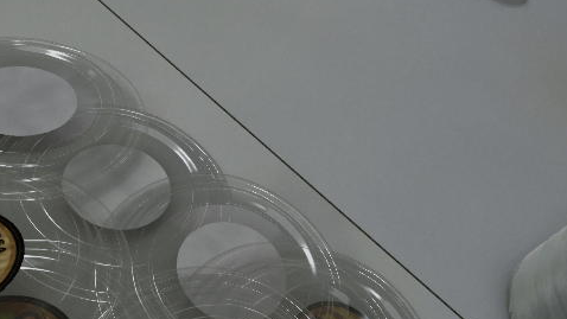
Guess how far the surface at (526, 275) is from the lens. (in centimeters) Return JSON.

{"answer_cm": 41.0}

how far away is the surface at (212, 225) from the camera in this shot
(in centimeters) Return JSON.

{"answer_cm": 33.2}

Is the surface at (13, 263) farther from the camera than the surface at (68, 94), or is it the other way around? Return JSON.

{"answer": "surface at (68, 94)"}

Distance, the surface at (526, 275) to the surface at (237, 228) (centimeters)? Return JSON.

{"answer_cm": 22.0}

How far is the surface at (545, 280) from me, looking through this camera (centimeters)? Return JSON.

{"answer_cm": 38.6}

